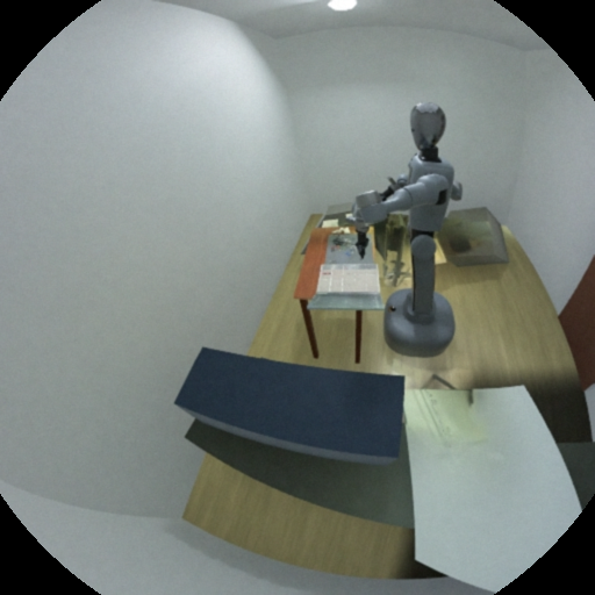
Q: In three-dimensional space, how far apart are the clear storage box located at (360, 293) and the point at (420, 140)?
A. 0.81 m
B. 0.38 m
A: A
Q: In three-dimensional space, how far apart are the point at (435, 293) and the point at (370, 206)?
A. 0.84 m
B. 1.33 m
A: B
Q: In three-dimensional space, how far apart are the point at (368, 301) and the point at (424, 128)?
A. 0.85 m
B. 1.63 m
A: A
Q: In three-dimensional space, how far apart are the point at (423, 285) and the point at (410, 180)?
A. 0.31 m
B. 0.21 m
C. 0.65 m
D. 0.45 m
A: C
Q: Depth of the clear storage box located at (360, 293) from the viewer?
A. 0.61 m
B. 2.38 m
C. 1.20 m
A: C
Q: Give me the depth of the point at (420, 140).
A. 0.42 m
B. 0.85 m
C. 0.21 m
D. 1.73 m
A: B
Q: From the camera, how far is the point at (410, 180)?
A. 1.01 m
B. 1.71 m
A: A
